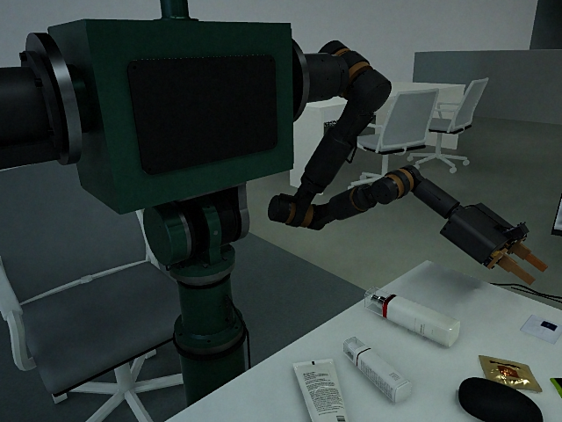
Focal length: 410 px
Please report the distance between the lens and the spot at (x=112, y=417).
Answer: approximately 1468 mm
Need depth of the gold sachet at (x=506, y=373) from the camera.
Answer: approximately 603 mm
The white bottle at (x=397, y=389): more than 300 mm from the lens or not? Yes or no?
Answer: yes
Estimate, in the real 3D scene, the distance from the gold sachet at (x=506, y=373) to the small white sample packet at (x=534, y=322).
Answer: approximately 165 mm
How much more remote from the camera is the spot at (x=327, y=295) than the white squeeze tube at (x=327, y=391)?
Answer: approximately 1587 mm
What's the straight distance from the white bottle at (x=397, y=389) over to the white squeeze tube at (x=327, y=391)?
Answer: approximately 94 mm
Going by depth from the camera, is the spot at (x=127, y=203) the nearer one relative to the small white sample packet at (x=534, y=322)? Yes or no?
Answer: yes
At what distance from the camera does the spot at (x=273, y=313) appear?
Answer: approximately 2014 mm
